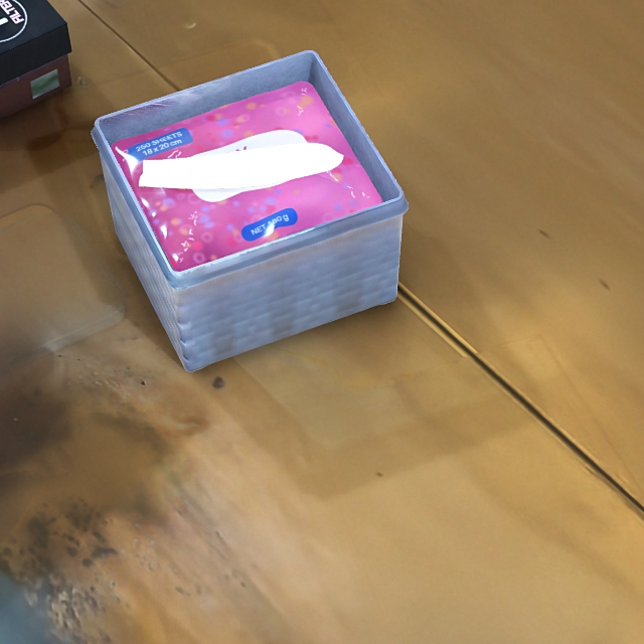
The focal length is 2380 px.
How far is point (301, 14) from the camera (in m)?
1.450
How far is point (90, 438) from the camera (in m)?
1.251
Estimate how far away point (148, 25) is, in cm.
144.7
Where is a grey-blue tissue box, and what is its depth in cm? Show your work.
Location: (261, 313)
Endpoints: (125, 251), (383, 160)
Size in pixels = √((383 - 125)² + (251 - 160)²) = 274 px
Physical size ≈ 15.1 cm
Distance from the camera = focal length · physical size / size in pixels = 2380 · 15.1 / 274 = 131.2 cm
